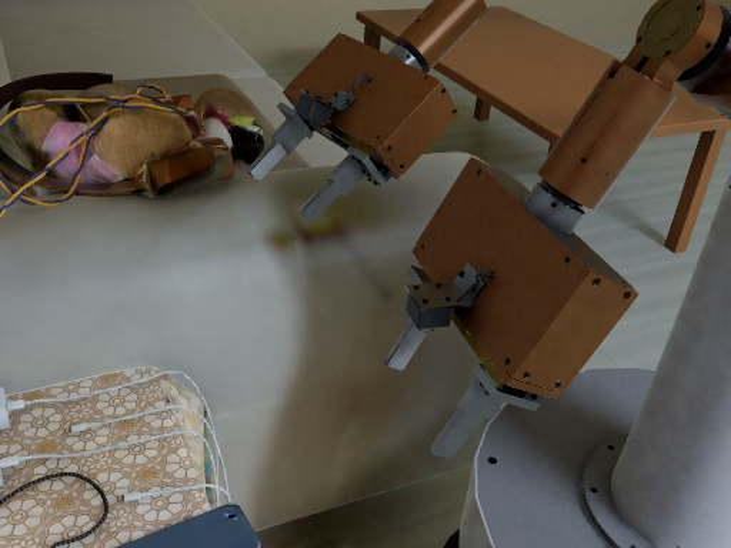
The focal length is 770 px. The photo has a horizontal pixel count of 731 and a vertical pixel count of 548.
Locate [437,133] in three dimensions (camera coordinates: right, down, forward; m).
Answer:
(0.064, -0.124, 0.685)

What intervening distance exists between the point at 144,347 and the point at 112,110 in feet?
0.943

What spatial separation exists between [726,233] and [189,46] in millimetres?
1714

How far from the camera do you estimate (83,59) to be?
6.425ft

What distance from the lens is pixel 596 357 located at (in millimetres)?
1777

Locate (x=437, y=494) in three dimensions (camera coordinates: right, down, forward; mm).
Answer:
(130, 396, 1392)

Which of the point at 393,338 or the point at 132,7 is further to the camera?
the point at 132,7

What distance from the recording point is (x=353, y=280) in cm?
97.2

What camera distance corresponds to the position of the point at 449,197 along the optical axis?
0.552 m

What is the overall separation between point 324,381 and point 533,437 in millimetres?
288

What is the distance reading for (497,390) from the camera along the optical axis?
0.459 m

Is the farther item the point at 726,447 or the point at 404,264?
the point at 404,264

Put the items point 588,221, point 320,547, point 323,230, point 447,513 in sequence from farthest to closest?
point 588,221 > point 447,513 > point 320,547 > point 323,230

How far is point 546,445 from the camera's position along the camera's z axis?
1.024m

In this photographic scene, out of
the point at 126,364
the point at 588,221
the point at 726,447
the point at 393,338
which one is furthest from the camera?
the point at 588,221

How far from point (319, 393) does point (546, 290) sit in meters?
0.633

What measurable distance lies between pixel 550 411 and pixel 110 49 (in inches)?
61.09

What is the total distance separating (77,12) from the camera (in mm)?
2323

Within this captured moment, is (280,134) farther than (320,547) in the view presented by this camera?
No

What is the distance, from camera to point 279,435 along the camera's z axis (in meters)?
1.047

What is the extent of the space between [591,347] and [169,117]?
672mm

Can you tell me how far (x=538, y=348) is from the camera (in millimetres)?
442

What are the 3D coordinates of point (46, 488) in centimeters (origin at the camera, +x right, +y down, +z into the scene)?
(-30.3, 20.4, 73.5)
